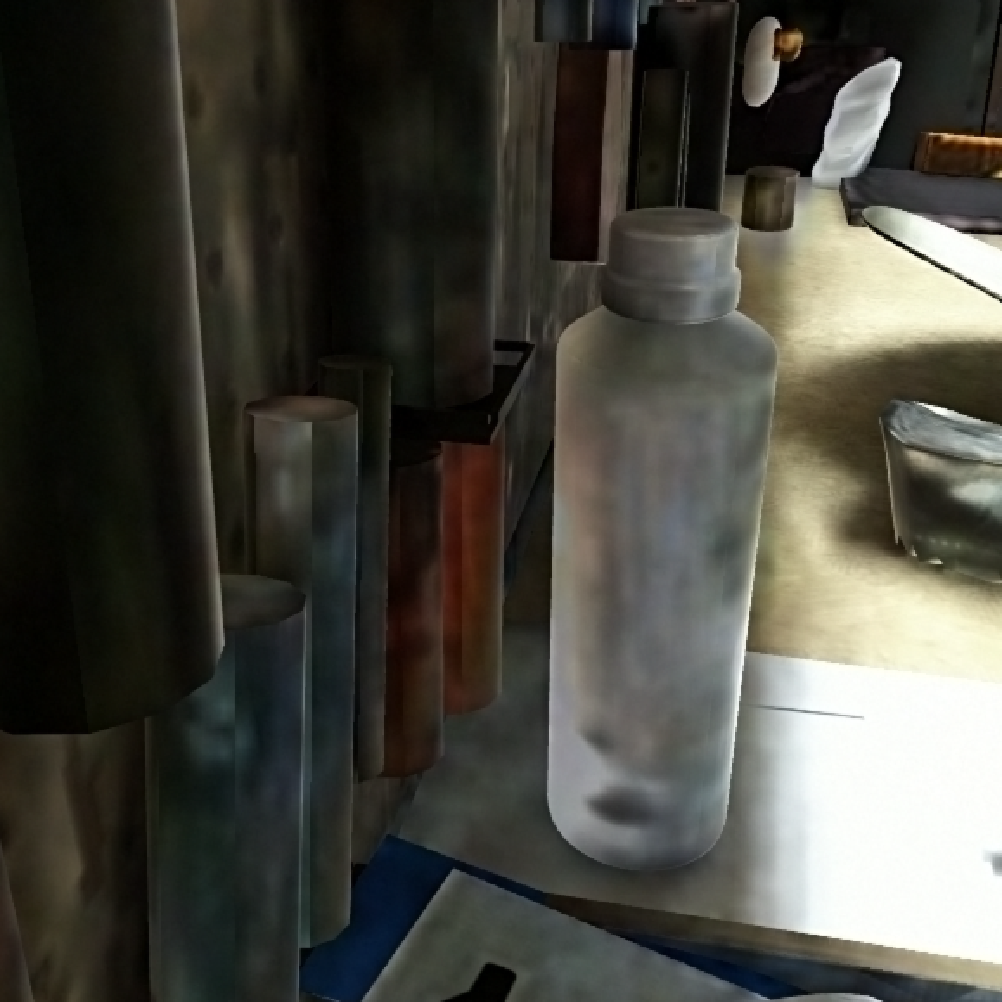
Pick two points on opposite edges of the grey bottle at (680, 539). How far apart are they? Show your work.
Real size ≈ 4.9 cm
Endpoints: (552, 536), (757, 541)
Size in pixels = √((757 - 552)² + (541 - 536)²) = 205 px
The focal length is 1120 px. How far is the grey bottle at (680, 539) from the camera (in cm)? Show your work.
Distance from the camera = focal length · real size / size in pixels = 1120 · 4.9 / 205 = 26.8 cm
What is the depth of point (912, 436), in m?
0.422
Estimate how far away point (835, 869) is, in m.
0.302
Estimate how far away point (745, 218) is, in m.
0.485
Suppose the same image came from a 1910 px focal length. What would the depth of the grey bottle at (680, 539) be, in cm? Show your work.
Distance from the camera = focal length · real size / size in pixels = 1910 · 4.9 / 205 = 45.7 cm
